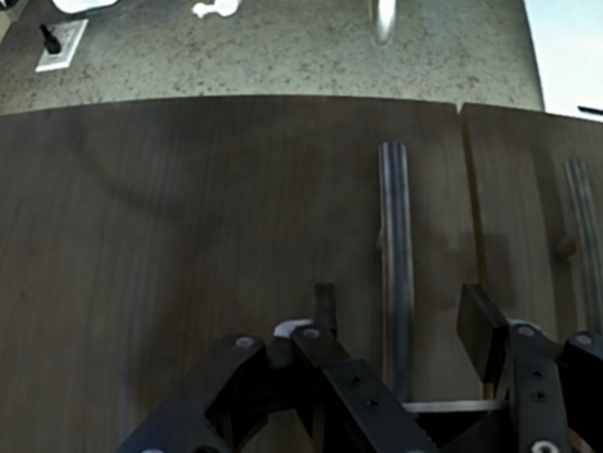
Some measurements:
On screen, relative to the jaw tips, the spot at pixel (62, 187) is higher.
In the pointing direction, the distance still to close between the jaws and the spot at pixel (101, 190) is 57 millimetres.
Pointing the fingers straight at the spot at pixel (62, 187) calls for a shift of 172 millimetres left and 38 millimetres up.
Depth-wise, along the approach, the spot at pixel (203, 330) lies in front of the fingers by 14 millimetres.
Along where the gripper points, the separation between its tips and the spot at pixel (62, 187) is 58 millimetres.
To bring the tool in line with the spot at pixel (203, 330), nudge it left.
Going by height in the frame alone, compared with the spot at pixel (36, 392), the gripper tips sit higher.
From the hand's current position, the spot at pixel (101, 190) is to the left.
